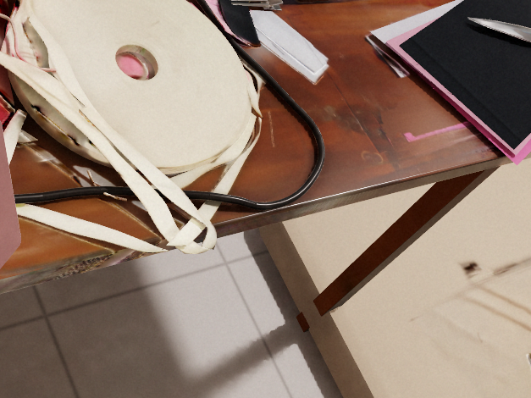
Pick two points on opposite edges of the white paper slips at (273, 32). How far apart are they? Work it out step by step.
Real size: about 7.9 cm
Endpoints: (249, 12), (320, 71)
Size in the image = sqrt((320 - 249)^2 + (71 - 12)^2) = 92 px
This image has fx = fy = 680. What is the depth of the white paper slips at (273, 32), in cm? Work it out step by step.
Depth = focal length * real size / size in the image = 680 * 7.9 / 92 = 58.4 cm
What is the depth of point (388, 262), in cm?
128.1
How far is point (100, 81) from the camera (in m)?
0.463
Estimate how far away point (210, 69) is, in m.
0.518
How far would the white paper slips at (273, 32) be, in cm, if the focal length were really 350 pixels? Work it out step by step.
Depth = focal length * real size / size in the image = 350 * 7.9 / 92 = 30.1 cm
